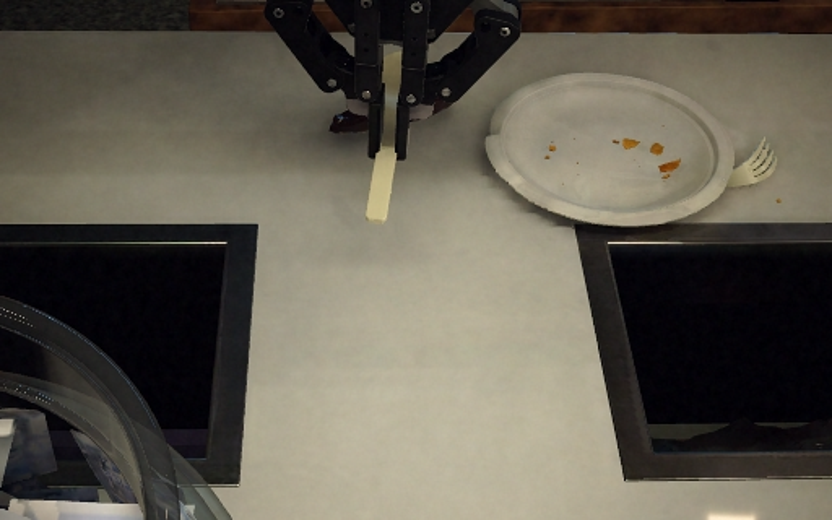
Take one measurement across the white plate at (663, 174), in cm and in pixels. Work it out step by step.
True size ≈ 15.0 cm
Opposite edges: (486, 149), (732, 149)
Size in pixels = 732 − 486 = 246 px
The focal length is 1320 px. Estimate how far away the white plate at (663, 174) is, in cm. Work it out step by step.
Depth = focal length × true size ÷ size in pixels = 1320 × 15.0 ÷ 246 = 80.5 cm
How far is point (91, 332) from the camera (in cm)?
103.8
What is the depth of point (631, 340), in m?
1.069
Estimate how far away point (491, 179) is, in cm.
79.1
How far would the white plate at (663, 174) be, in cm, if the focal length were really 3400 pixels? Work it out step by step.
Depth = focal length × true size ÷ size in pixels = 3400 × 15.0 ÷ 246 = 207.3 cm
